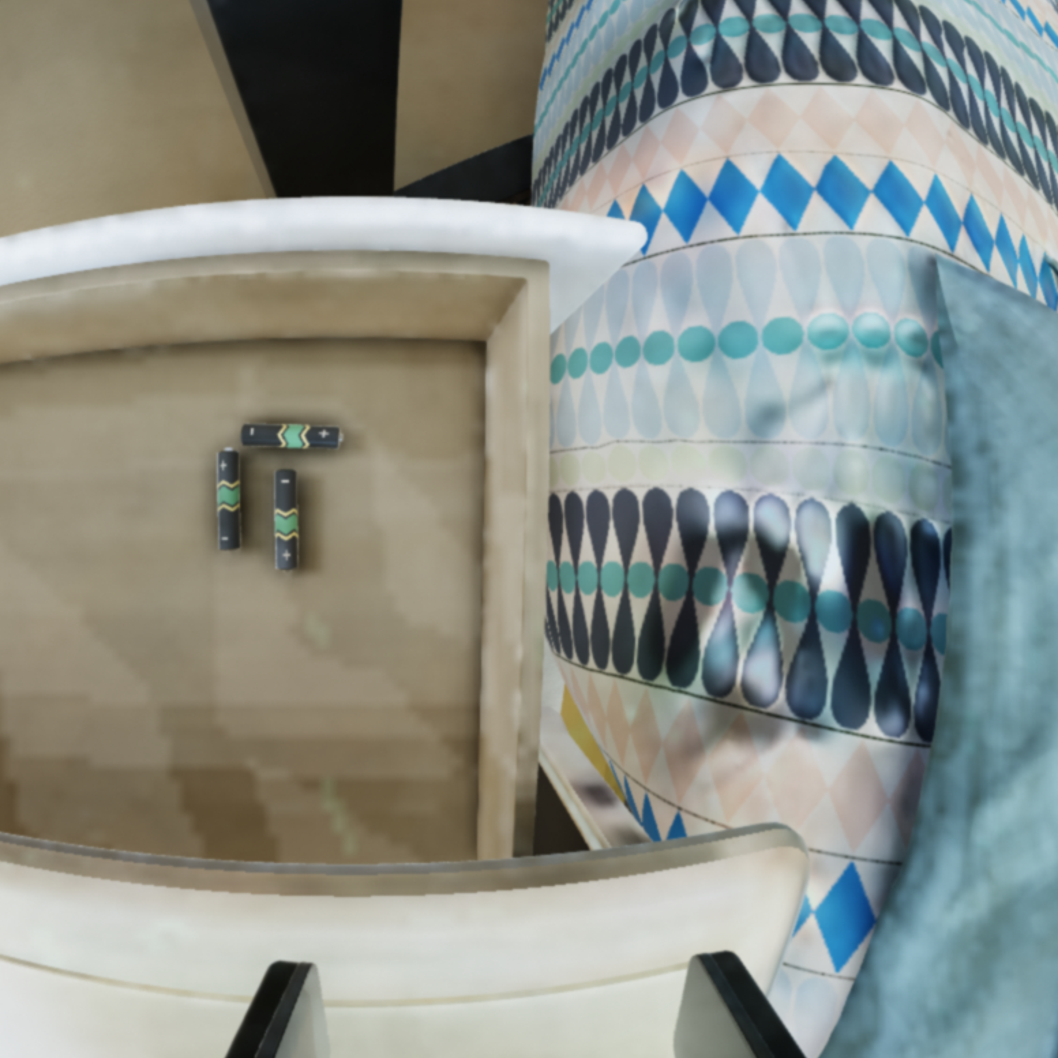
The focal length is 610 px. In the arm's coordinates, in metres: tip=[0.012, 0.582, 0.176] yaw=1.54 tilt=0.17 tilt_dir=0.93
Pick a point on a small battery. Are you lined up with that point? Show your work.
Small battery: at (289, 431)
Where the gripper would land: (422, 661)
Gap right in the picture: about -0.055 m
Gap up in the picture: about 0.100 m
Picture right, in the arm's axes = (cos(yaw), sin(yaw)) = (cos(1.54), sin(1.54)) = (0.031, 1.000)
Picture up, in the arm's axes = (-sin(yaw), cos(yaw)) = (-1.000, 0.031)
Move = gap right * picture right + gap up * picture up = -0.055 * (0.031, 1.000) + 0.100 * (-1.000, 0.031) = (-0.102, -0.052) m
Target = tip + move = (0.012, 0.582) + (-0.102, -0.052) = (-0.090, 0.530) m
Distance to move = sqrt((-0.102)^2 + (-0.052)^2) = 0.114 m
Lined up (within 0.02 m)? 0.114 >= 0.02, so no
